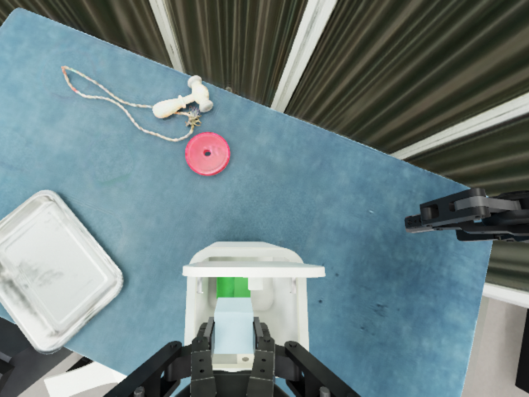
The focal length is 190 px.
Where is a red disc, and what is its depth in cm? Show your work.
Pixel: (222, 152)
Endpoints: (185, 154), (229, 154)
Apparent size = 229 - 185 = 44 px
Physical size ≈ 9.4 cm
Depth = focal length · physical size / apparent size = 190 · 9.4 / 44 = 40.6 cm
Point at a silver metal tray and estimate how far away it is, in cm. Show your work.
Pixel: (54, 281)
Endpoints: (5, 217), (87, 322)
Apparent size = √((87 - 5)² + (322 - 217)²) = 133 px
Physical size ≈ 26.2 cm
Depth = focal length · physical size / apparent size = 190 · 26.2 / 133 = 37.4 cm
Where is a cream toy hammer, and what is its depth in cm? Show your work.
Pixel: (164, 110)
Endpoints: (160, 118), (207, 89)
Apparent size = √((207 - 160)² + (118 - 89)²) = 55 px
Physical size ≈ 11.9 cm
Depth = focal length · physical size / apparent size = 190 · 11.9 / 55 = 41.1 cm
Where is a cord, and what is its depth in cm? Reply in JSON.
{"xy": [192, 120], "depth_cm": 42.7}
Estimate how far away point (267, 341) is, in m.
0.144
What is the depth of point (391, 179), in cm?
42.7
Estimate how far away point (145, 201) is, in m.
0.408
